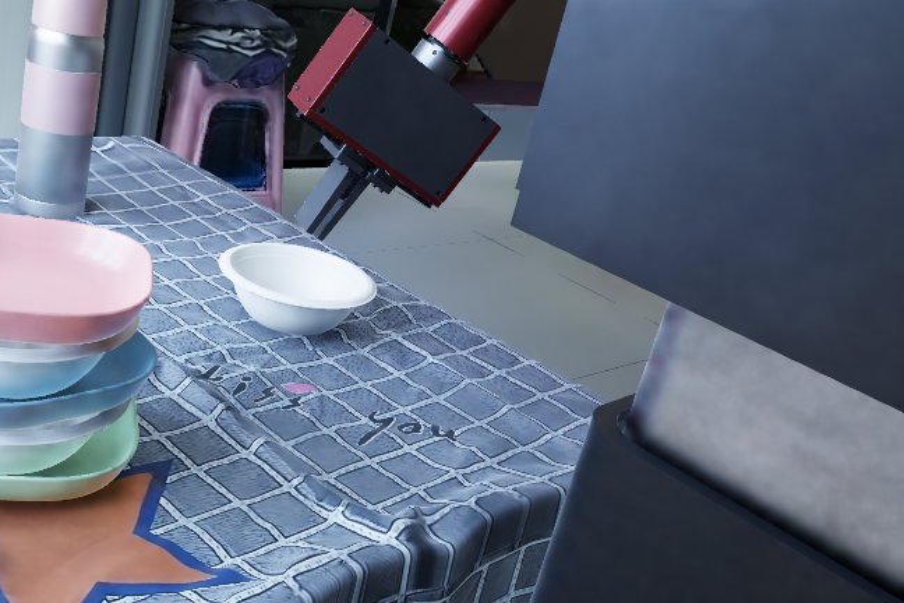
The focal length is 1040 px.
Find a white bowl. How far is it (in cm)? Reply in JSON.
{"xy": [290, 289], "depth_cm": 95.5}
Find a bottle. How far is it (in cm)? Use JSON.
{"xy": [43, 186], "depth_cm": 100.5}
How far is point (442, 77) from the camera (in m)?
0.802
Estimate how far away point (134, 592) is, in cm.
54.9
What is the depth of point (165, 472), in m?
0.662
